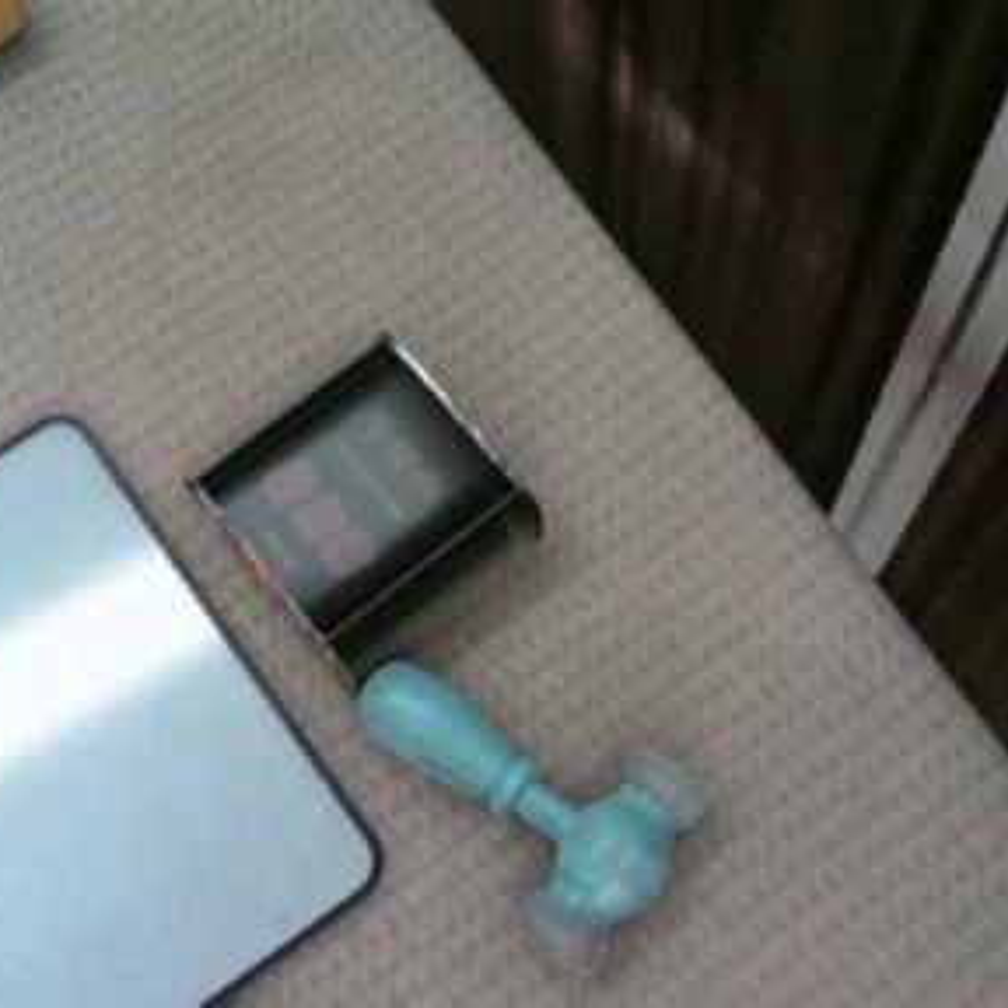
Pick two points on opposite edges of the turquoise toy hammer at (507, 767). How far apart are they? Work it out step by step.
True size ≈ 12.2 cm
Edge pixels: (388, 664), (655, 895)
Size in pixels = √((655 - 388)² + (895 - 664)²) = 353 px
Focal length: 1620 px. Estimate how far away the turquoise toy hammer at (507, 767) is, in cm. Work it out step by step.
Depth = focal length × true size / size in pixels = 1620 × 12.2 / 353 = 56.0 cm
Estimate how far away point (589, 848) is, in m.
0.540
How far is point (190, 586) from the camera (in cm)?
60.7
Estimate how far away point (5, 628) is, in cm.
60.6
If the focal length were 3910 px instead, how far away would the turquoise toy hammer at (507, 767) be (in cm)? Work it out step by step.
Depth = focal length × true size / size in pixels = 3910 × 12.2 / 353 = 135.1 cm
